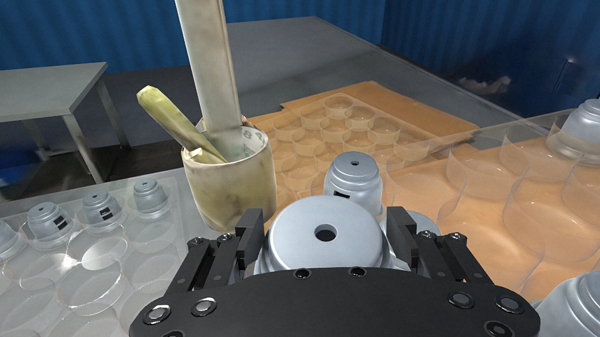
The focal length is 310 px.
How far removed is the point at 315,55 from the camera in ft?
5.840

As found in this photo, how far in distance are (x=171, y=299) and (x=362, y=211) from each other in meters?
0.088

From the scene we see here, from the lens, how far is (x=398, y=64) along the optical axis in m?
1.608

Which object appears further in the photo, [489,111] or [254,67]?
[254,67]

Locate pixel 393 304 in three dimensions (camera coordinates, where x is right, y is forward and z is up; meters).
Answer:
(0.022, 0.071, -0.031)

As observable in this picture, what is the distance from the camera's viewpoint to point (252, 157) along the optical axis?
30.3cm

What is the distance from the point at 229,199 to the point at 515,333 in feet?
0.920

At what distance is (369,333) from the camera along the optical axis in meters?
0.063

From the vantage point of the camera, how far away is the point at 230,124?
350 millimetres

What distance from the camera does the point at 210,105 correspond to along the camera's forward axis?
1.083 ft

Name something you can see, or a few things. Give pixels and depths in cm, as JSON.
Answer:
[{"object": "cylindrical holder", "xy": [212, 190], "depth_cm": 30.9}]

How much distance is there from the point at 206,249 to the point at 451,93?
1417 millimetres

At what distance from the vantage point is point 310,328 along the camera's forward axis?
6.6cm

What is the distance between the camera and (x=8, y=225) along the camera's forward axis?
726mm

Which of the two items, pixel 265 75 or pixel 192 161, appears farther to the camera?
pixel 265 75

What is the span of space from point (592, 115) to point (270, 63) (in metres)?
1.472

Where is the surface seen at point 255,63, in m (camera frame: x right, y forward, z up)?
(-0.248, 1.689, 0.583)

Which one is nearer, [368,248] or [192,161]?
[368,248]
